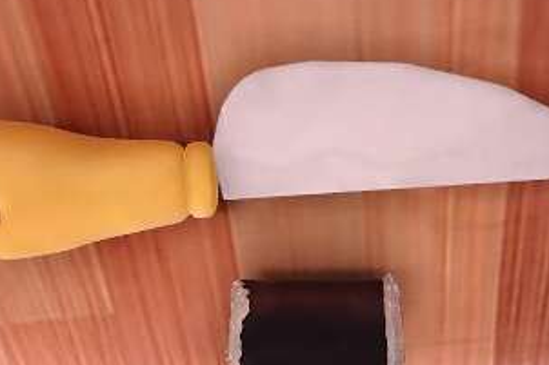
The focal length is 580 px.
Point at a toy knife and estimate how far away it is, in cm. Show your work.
Position in the image: (391, 133)
Endpoints: (247, 74), (266, 197)
Size in the image = sqrt((266 - 247)^2 + (197 - 74)^2) = 124 px
Real size: about 2.4 cm
Distance from the camera = focal length * real size / size in the image = 580 * 2.4 / 124 = 11.2 cm
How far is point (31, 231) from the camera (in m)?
0.108
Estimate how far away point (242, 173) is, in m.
0.112
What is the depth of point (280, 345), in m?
0.111
